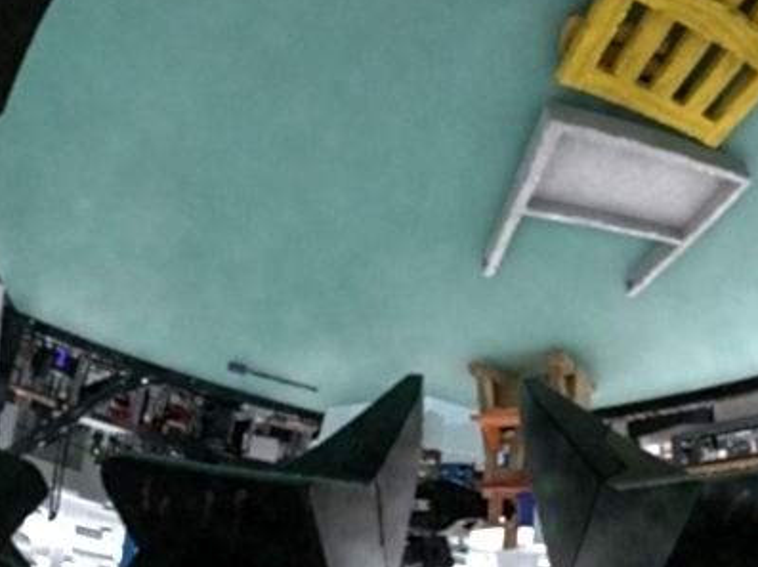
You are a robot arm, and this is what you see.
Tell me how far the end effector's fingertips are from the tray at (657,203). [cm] Approximately 13.1 cm.
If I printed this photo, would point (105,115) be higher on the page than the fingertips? Yep.
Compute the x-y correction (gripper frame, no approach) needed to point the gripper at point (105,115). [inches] 6.4 in to the left and 3.7 in up.
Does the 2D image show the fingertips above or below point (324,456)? Above.
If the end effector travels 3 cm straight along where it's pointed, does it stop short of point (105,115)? Yep.
